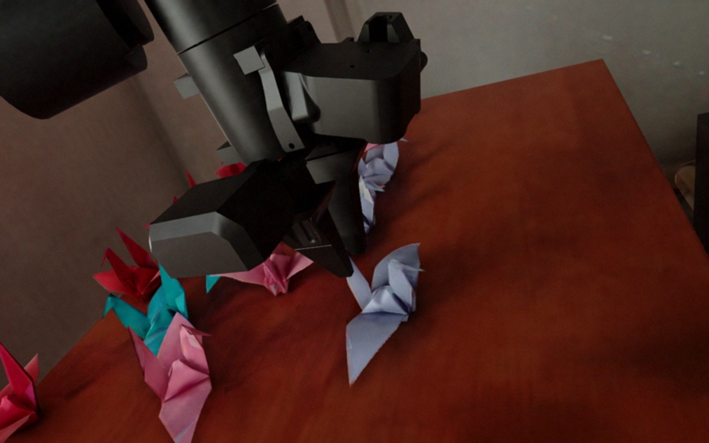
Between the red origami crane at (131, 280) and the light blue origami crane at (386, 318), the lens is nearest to the light blue origami crane.
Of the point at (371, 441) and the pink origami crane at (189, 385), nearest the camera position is the point at (371, 441).
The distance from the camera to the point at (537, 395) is 9.8 in.
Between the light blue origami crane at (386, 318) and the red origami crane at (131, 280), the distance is 10.5 in.
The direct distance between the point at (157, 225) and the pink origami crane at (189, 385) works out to 5.8 in.
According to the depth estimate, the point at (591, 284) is 11.8 in from the camera.
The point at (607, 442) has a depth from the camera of 8.6 in.
